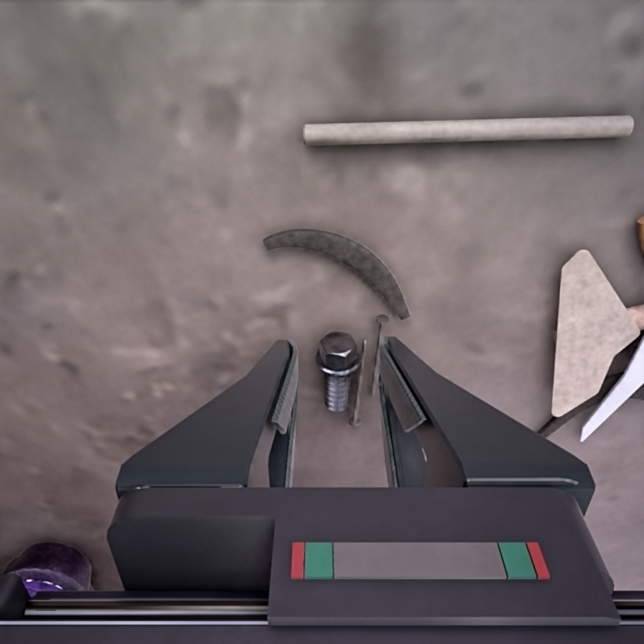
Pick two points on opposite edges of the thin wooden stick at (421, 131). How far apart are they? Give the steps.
Real size ≈ 8.2 cm
Opposite edges: (303, 135), (633, 126)
Size in the image = √((633 - 303)² + (135 - 126)²) = 330 px
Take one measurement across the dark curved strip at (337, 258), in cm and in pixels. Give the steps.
Real size ≈ 4.0 cm
Opposite edges: (283, 230), (401, 292)
Size in the image = √((401 - 283)² + (292 - 230)²) = 133 px
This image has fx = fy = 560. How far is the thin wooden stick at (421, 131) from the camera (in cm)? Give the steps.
Depth = focal length × real size / size in the image = 560 × 8.2 / 330 = 13.9 cm
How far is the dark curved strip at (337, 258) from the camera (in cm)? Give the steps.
Depth = focal length × real size / size in the image = 560 × 4.0 / 133 = 16.8 cm
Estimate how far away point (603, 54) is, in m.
0.133
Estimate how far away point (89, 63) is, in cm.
13.5
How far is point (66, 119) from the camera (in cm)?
14.2
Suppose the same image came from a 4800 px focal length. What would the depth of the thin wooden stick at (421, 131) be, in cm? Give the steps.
Depth = focal length × real size / size in the image = 4800 × 8.2 / 330 = 119.3 cm
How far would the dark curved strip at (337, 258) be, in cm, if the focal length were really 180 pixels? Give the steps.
Depth = focal length × real size / size in the image = 180 × 4.0 / 133 = 5.4 cm
